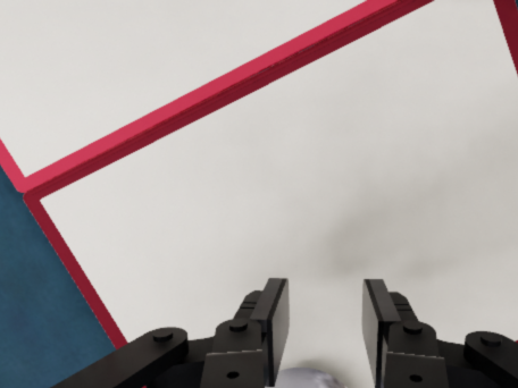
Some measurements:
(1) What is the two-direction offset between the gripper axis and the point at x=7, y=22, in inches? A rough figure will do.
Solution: Left 5 inches and up 4 inches
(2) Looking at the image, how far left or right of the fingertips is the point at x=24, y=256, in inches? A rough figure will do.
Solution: Left 6 inches
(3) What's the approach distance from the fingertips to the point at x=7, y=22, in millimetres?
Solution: 44 millimetres
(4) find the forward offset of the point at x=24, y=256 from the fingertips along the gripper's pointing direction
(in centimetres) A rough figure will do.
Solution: 5 centimetres
